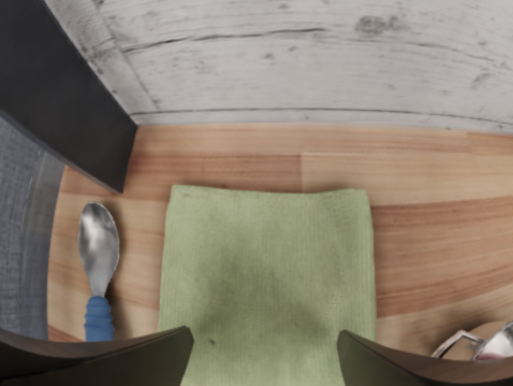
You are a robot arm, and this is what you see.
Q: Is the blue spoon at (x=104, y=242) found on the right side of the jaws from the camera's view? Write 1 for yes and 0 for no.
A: 0
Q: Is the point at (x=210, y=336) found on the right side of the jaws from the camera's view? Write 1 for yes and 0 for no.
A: 0
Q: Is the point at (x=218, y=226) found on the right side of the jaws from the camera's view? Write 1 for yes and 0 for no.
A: 0
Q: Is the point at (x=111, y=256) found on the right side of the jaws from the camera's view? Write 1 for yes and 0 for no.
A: 0
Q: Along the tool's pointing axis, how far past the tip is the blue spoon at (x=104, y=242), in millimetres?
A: 35 mm
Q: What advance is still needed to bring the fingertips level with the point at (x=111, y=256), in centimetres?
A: 3.0 cm
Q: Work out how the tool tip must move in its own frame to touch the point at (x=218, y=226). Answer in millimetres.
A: left 23 mm; up 34 mm; forward 39 mm
